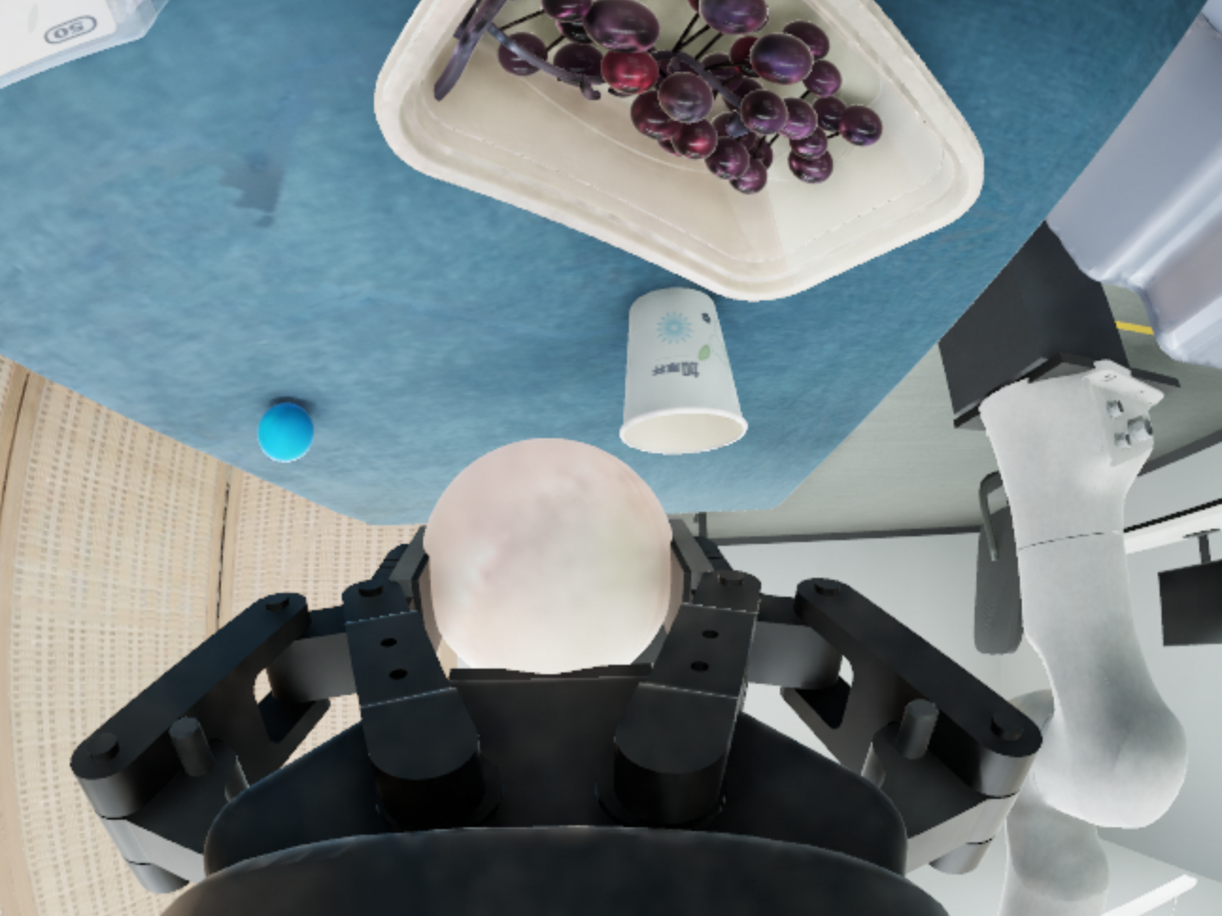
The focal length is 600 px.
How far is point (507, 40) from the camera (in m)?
0.136
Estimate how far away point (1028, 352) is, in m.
0.388
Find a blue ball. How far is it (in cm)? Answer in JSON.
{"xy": [291, 429], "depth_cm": 44.7}
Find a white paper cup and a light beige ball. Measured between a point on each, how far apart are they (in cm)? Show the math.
White paper cup: at (677, 342), depth ≈ 31.3 cm
Light beige ball: at (556, 567), depth ≈ 11.7 cm
Difference in the image plane ≈ 12.3 cm
Depth difference = 31.3 - 11.7 = 19.6 cm
Straight-line distance = √(difference in the image plane² + depth difference²) = √(12.3² + 19.6²) = 23.1 cm
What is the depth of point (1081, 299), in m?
0.388
